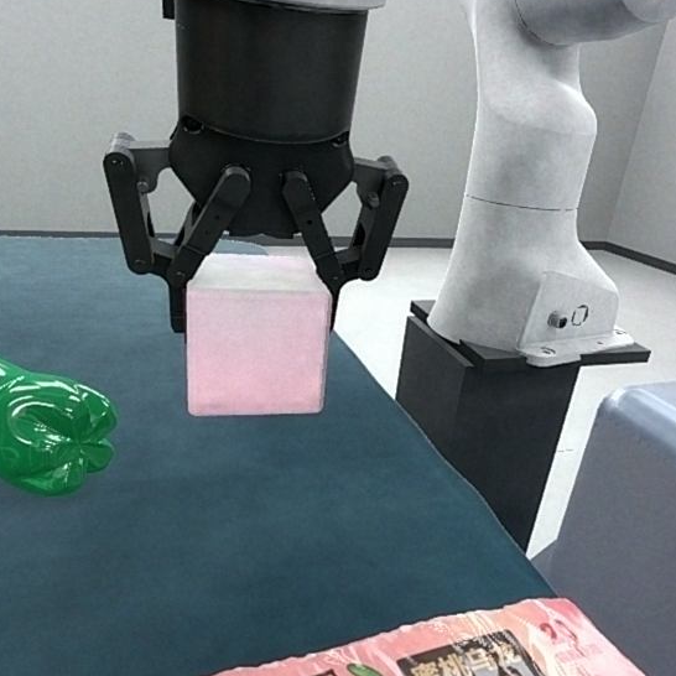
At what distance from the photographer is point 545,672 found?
0.183 meters

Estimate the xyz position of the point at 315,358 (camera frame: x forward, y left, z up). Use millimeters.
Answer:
(293, 12, -11)

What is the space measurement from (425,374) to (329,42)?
1.480 feet

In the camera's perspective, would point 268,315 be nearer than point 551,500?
Yes

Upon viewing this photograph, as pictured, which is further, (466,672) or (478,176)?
(478,176)

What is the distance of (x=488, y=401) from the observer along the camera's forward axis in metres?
0.569

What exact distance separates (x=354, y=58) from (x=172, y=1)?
0.337 ft

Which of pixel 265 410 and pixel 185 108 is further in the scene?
pixel 265 410

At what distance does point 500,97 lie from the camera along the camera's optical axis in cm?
51.4

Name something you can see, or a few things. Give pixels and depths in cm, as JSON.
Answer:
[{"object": "pale pink cube block", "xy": [274, 341], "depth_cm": 28.4}, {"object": "green plastic bottle", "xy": [66, 421], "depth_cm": 29.4}]

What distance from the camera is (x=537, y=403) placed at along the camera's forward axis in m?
0.591

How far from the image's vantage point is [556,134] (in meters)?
0.496

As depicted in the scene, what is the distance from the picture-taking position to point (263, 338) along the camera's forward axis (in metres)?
0.283

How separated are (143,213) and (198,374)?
8.0cm

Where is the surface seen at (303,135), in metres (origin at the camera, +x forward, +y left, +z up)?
(0.226, 0.013, 0.079)

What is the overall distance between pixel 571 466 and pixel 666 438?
1460 millimetres

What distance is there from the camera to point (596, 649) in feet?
0.640

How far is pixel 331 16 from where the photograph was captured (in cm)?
20.4
